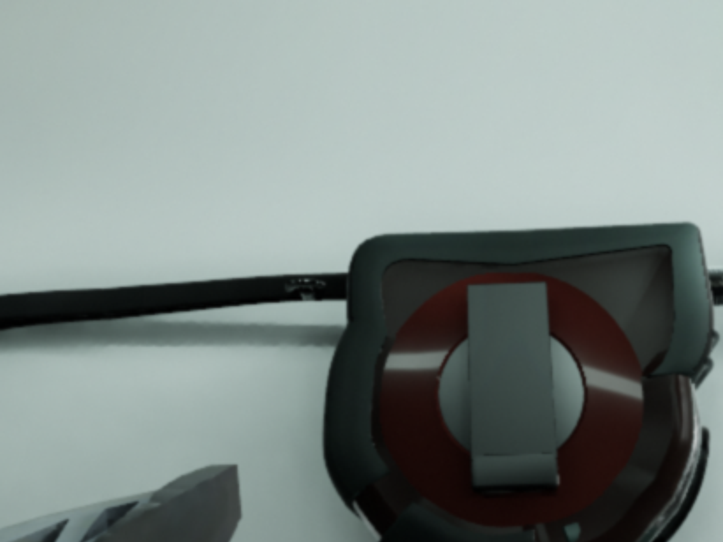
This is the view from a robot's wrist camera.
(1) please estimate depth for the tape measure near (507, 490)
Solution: about 16.7 centimeters
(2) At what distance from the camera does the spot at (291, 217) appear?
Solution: about 25.3 centimeters
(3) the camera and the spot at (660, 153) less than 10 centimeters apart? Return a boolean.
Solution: false
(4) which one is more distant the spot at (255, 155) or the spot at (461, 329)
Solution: the spot at (255, 155)
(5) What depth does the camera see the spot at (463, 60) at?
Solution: about 26.8 centimeters
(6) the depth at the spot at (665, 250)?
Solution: about 18.6 centimeters
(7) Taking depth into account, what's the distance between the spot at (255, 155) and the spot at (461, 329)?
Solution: about 10.8 centimeters
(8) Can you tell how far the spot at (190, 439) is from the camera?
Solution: about 23.0 centimeters
